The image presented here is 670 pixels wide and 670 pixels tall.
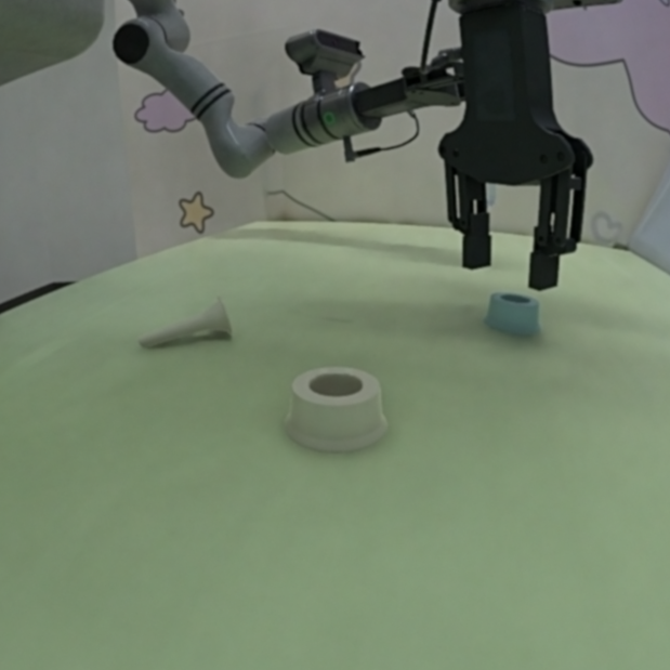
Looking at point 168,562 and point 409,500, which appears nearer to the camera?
point 168,562

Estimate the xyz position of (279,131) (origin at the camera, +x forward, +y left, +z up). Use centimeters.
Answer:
(51.9, 6.0, 23.7)

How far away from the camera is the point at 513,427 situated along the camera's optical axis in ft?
0.529

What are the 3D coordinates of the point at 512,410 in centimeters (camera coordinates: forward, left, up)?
(17.3, -6.8, -2.7)

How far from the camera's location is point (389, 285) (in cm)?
35.2

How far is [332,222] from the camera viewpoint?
74.4 centimetres

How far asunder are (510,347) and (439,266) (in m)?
0.198

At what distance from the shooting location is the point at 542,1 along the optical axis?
0.609 ft

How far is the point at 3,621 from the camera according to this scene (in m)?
0.075

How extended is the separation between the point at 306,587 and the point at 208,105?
1.911ft

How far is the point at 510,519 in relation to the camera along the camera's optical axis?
116mm

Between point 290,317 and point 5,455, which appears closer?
point 5,455

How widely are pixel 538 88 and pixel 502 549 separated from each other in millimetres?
212

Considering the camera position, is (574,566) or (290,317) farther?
(290,317)

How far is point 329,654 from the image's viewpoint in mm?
78

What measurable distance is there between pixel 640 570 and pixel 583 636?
0.096ft

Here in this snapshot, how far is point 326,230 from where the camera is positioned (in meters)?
0.654
